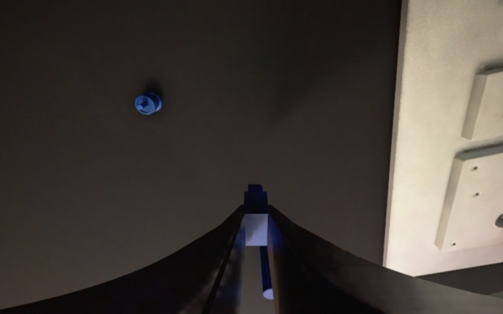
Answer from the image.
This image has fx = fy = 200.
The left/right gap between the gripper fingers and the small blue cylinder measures 3 in to the left.
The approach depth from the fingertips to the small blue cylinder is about 3 in.
